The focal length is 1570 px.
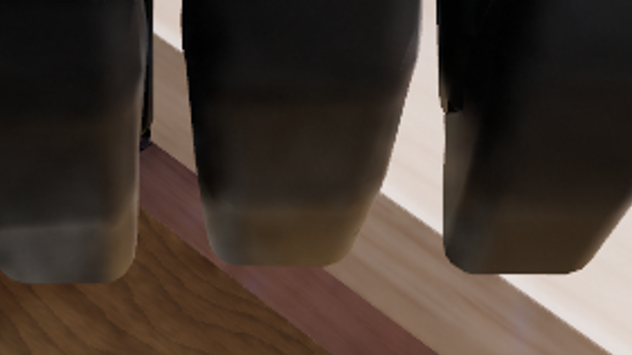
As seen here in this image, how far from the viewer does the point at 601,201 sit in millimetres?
122

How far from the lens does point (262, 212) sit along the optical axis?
0.119m

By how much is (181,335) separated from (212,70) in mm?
266

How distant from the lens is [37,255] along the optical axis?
124 millimetres

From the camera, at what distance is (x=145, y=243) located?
0.380 m

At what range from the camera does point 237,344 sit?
14.24 inches

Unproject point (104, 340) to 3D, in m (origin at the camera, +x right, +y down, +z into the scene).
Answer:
(-0.048, 0.037, 0.356)

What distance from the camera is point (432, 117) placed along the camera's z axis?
0.854 ft

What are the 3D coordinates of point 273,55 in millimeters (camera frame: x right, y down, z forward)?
(-3, -8, 98)

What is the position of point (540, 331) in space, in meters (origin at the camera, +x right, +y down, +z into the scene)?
(0.034, 0.023, 0.236)

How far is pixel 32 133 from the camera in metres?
0.097

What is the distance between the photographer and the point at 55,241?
4.66 inches

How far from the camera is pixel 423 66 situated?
270 millimetres
